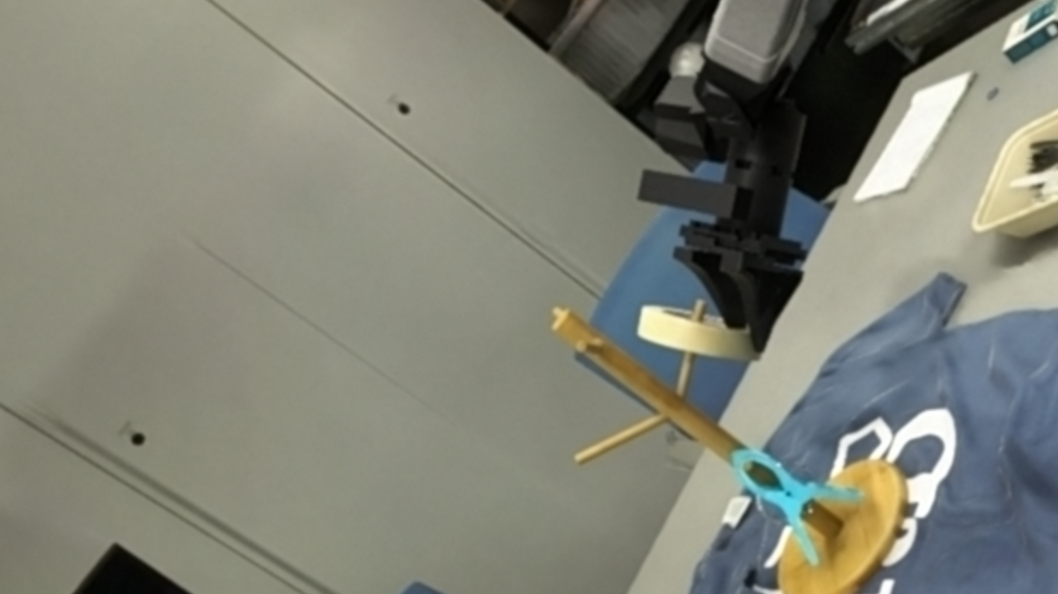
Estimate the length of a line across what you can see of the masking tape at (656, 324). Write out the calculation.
True size ≈ 10.1 cm
Opposite edges: (640, 322), (753, 344)
Size in pixels = √((753 - 640)² + (344 - 322)²) = 115 px
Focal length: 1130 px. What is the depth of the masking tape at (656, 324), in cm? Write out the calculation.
Distance from the camera = focal length × true size / size in pixels = 1130 × 10.1 / 115 = 99.2 cm
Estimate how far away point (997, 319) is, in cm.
110.8
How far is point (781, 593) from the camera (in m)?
1.110
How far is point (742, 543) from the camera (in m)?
1.237
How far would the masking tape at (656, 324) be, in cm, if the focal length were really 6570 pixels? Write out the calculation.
Distance from the camera = focal length × true size / size in pixels = 6570 × 10.1 / 115 = 577.0 cm
